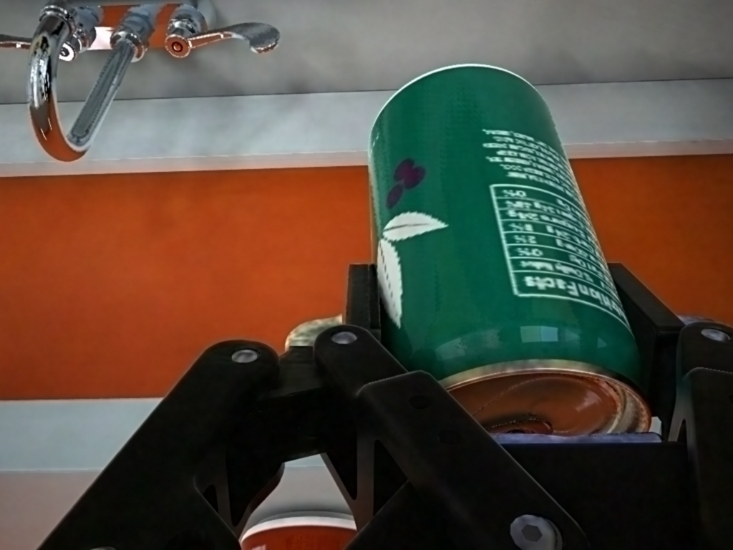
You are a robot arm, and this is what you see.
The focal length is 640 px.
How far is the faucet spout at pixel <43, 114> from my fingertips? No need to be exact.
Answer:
around 36 centimetres
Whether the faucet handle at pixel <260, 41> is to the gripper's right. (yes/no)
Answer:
no
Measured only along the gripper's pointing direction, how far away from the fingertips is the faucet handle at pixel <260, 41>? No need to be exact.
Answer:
around 42 centimetres
